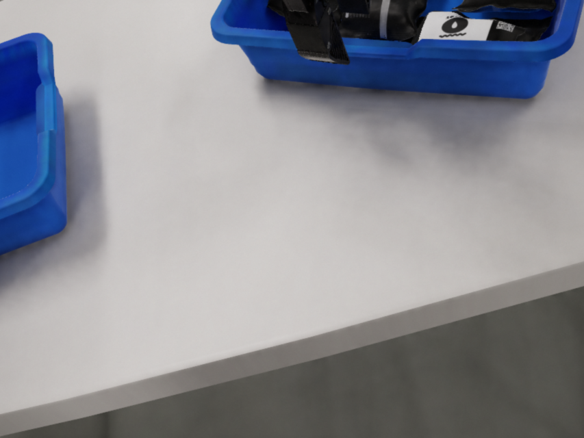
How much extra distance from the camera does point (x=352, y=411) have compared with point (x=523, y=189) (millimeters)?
717

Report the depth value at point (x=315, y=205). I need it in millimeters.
575

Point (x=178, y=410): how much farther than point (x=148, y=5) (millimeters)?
522

